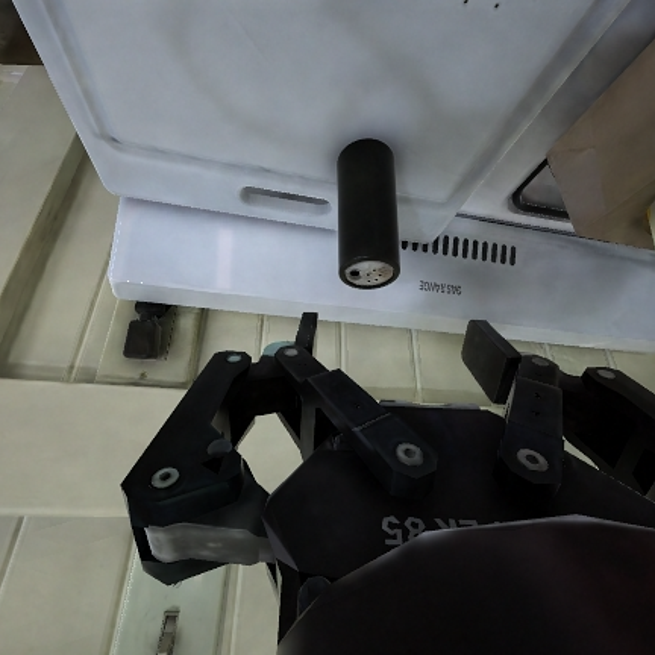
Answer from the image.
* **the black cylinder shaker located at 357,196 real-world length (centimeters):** 9.9
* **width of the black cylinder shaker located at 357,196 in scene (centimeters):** 3.6
